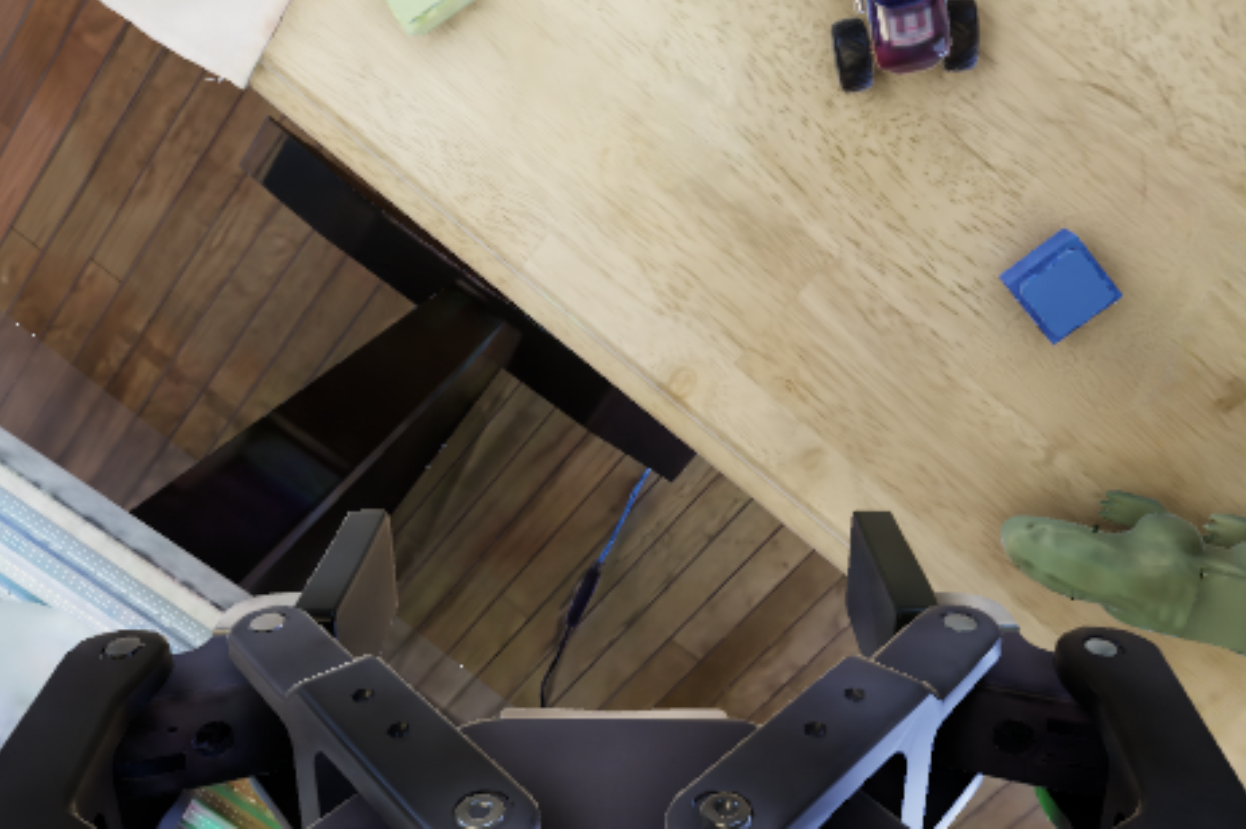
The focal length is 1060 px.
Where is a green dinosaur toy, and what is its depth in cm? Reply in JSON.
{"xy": [1131, 574], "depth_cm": 41.9}
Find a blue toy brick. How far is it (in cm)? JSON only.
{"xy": [1064, 305], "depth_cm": 41.6}
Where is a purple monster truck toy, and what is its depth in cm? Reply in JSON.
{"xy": [924, 20], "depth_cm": 37.4}
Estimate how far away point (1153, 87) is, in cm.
41.0
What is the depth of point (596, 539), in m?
1.516
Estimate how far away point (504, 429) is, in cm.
148.0
